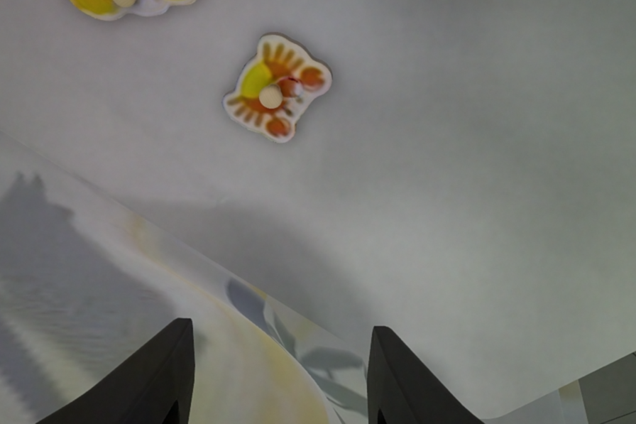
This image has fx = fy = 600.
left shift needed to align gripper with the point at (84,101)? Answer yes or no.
yes
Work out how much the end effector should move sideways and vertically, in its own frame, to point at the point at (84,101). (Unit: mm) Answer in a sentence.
It's 123 mm left and 34 mm down.
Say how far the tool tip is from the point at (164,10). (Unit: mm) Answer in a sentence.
Distance is 229 mm.
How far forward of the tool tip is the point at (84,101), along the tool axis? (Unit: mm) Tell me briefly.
240 mm along the approach axis.
